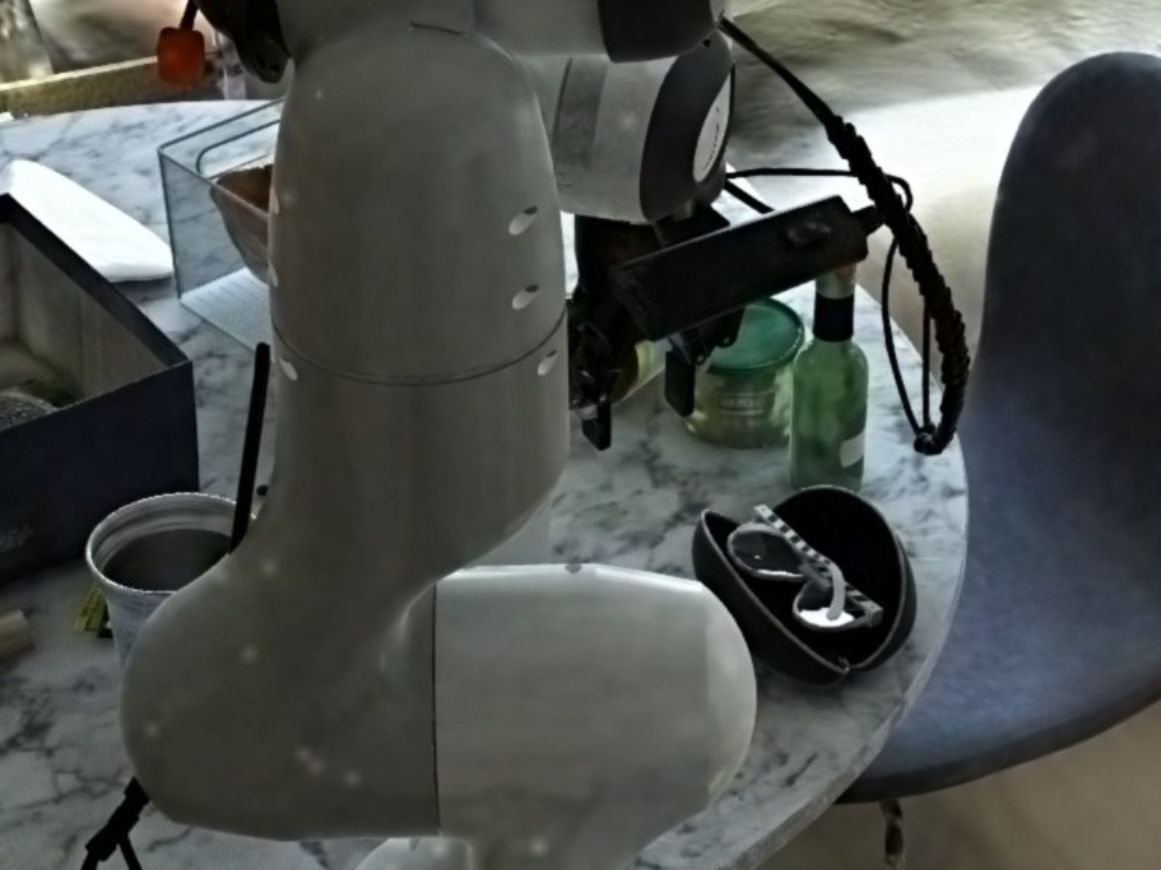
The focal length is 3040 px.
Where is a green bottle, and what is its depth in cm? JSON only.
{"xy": [825, 425], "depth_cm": 193.2}
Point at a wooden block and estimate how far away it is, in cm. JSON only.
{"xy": [11, 626], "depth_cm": 182.4}
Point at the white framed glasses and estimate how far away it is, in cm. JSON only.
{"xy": [784, 549], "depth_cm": 190.4}
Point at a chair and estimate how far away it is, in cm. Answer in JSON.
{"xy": [1142, 473], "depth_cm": 244.9}
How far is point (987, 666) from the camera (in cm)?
230.7
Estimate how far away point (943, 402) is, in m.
1.530
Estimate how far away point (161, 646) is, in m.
1.199
